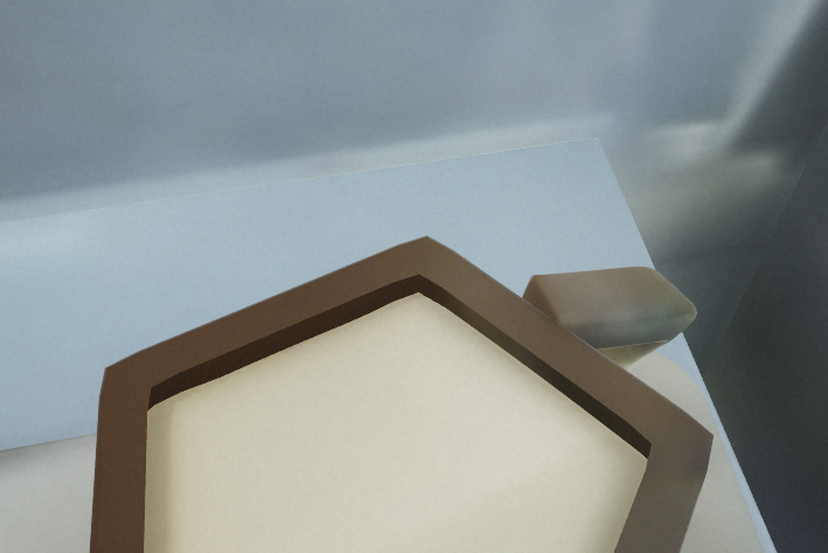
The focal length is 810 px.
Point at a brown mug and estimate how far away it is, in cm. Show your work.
Location: (369, 513)
Endpoints: (92, 506), (683, 544)
Apparent size = √((683 − 92)² + (544 − 506)²) = 592 px
Real size ≈ 8.3 cm
Depth = focal length × real size / apparent size = 810 × 8.3 / 592 = 11.4 cm
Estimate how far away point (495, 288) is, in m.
0.14
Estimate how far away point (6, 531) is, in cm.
19.1
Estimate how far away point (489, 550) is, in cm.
11.5
